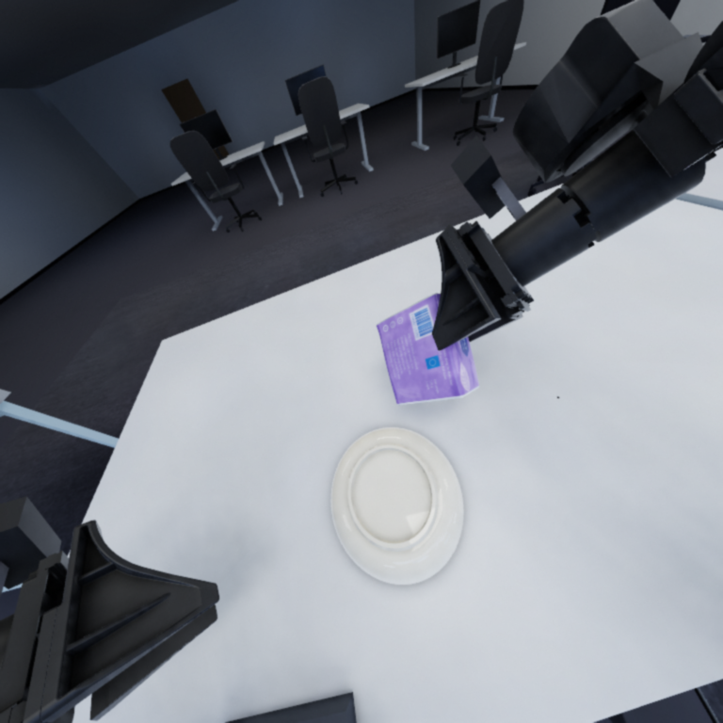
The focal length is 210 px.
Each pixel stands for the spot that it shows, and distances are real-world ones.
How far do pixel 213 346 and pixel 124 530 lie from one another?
0.40 m

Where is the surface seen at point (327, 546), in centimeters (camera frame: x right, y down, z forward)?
(-4.6, 24.6, 28.0)

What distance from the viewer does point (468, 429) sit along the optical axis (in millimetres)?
319

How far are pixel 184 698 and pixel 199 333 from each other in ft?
2.24

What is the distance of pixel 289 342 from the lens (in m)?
0.53

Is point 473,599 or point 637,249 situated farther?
point 637,249

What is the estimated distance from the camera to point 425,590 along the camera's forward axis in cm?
23.7

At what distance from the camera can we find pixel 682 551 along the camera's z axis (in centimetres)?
21.2

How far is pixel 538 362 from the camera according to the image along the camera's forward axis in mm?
352

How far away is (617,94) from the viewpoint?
128 millimetres

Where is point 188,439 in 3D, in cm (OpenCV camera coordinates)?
(-35.3, 15.9, 43.0)

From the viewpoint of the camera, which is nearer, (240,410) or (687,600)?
(687,600)

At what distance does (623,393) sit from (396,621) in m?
0.42

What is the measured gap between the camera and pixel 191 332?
65.5 cm

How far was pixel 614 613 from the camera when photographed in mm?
201

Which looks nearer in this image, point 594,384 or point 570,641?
point 570,641

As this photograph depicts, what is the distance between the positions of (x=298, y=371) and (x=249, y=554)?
302 mm
